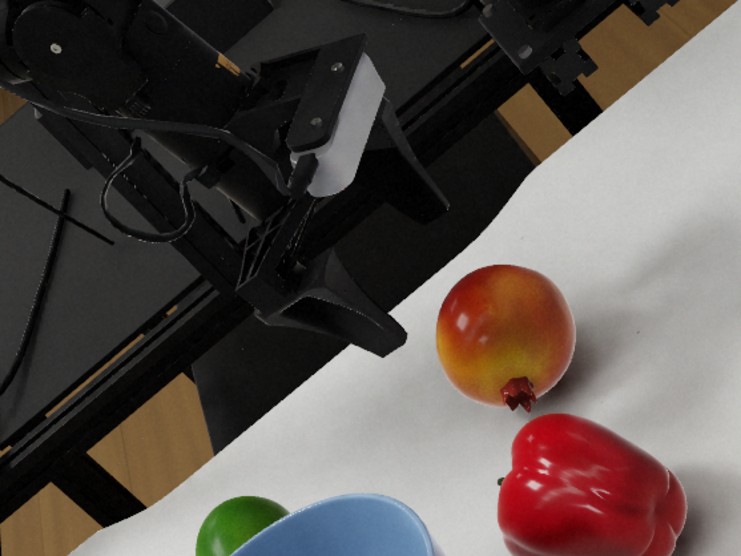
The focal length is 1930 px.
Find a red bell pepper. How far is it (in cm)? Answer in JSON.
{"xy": [628, 508], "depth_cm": 89.3}
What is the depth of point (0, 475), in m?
1.457
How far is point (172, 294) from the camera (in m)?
1.466
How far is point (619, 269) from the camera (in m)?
1.129
